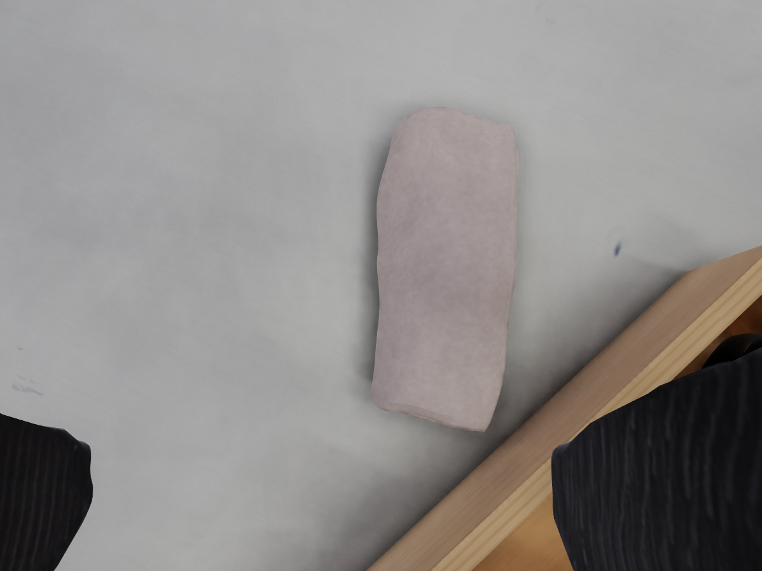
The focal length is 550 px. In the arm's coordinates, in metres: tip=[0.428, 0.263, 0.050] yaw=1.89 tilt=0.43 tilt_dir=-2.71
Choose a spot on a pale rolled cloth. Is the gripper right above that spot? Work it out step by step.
Pale rolled cloth: at (437, 159)
Where the gripper would land: (356, 381)
Offset right in the image ≈ 0.028 m
Offset up in the image ≈ 0.072 m
Image right, in the arm's axes = (cos(yaw), sin(yaw)) = (cos(1.89), sin(1.89)) = (-0.314, 0.949)
Image up, in the arm's axes = (-sin(yaw), cos(yaw)) = (-0.949, -0.314)
Move = offset right * image right + offset up * image up = 0.028 * (-0.314, 0.949) + 0.072 * (-0.949, -0.314) = (-0.077, 0.004) m
New position = tip + move = (0.428, 0.263) + (-0.077, 0.004) = (0.351, 0.267) m
Distance to move = sqrt((-0.077)^2 + 0.004^2) = 0.077 m
Lined up (within 0.02 m)? 0.077 >= 0.02, so no
